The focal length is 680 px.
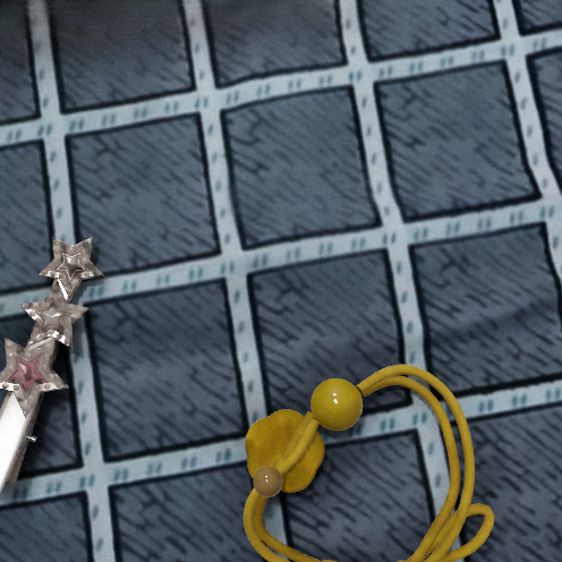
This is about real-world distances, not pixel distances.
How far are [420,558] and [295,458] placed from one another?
1.38 inches

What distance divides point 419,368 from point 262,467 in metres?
0.04

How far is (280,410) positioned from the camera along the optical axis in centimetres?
15.5

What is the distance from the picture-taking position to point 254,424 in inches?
6.06

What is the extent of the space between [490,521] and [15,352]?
0.11m

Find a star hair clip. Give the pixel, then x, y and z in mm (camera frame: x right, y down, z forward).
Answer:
[13, 429], at (-59, 33, 148)

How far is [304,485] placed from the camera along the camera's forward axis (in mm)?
152

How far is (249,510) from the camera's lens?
14.9cm

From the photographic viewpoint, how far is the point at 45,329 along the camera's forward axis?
0.498ft

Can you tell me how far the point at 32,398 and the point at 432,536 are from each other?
0.09 meters

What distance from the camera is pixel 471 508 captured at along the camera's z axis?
0.504ft

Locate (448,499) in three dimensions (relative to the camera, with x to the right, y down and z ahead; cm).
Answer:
(3.7, 4.9, 15.4)

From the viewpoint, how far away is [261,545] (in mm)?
151

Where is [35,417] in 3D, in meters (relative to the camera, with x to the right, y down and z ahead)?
(-0.057, 0.031, 0.155)

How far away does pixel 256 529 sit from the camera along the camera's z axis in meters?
0.15

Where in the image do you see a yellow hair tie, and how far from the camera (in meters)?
(272,449), 0.152 meters
